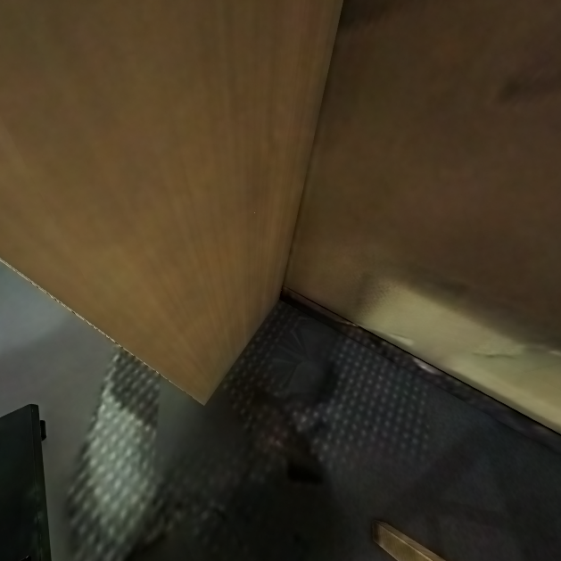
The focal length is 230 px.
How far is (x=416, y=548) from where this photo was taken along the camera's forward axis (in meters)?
0.247

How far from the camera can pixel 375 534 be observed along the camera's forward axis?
1.056 feet

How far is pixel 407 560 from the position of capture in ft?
0.807

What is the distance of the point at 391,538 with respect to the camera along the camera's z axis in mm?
289

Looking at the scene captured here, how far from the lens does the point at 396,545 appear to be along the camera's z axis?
0.274 metres

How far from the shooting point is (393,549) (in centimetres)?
27.4

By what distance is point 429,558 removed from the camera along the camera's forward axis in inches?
8.74

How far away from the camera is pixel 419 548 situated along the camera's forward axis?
0.246m

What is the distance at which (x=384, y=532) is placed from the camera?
0.305 m
